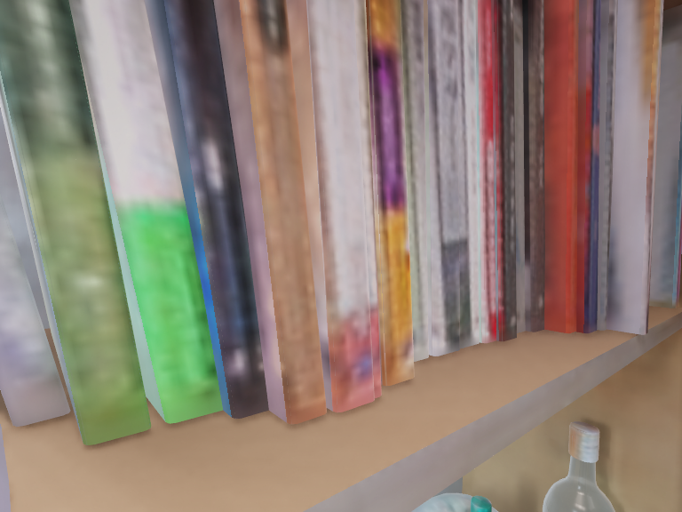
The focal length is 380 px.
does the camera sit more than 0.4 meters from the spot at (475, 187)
No.
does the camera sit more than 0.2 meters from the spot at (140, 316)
No.
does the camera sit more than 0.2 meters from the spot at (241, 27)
No.
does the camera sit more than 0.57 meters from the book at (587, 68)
No.
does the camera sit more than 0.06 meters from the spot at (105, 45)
Yes.
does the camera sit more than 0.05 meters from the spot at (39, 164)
Yes.
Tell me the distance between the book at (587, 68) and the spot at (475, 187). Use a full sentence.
The vector from the book at (587, 68) to the spot at (475, 187) has a length of 0.130 meters.
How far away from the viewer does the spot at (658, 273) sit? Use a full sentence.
From where the picture was taken, the spot at (658, 273) is about 0.429 meters away.
